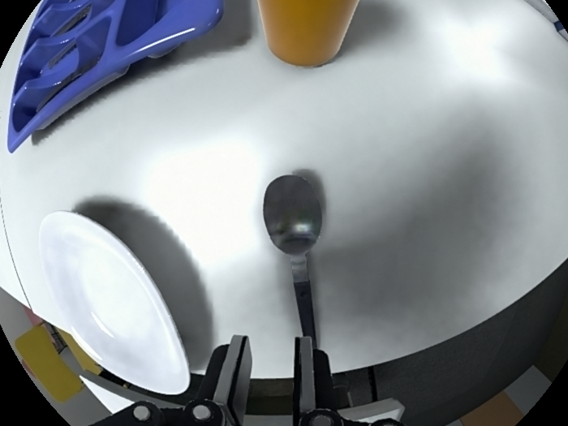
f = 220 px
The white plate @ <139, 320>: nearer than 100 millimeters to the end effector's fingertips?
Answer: No
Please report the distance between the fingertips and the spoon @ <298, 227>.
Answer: Estimated at 90 millimeters.
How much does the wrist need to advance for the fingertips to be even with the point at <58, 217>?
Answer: Close to 42 millimeters.
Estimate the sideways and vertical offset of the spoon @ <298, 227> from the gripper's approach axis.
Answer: The in-plane displacement from the gripper axis to the spoon @ <298, 227> amounts to 13 millimeters to the right and 35 millimeters up.
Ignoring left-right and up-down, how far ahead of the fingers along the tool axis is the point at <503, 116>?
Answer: 85 millimeters ahead.
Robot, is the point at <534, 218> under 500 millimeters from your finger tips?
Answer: Yes
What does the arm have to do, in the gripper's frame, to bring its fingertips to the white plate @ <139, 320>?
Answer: The gripper should go 153 millimeters to the left, 74 millimeters down and 75 millimeters forward.
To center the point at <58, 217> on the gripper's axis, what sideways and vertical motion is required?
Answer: Aligning the claw with the point at <58, 217> in the gripper frame takes 204 millimeters to the left and 44 millimeters up.
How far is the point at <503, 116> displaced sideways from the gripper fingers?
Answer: It comes to 232 millimeters to the right.
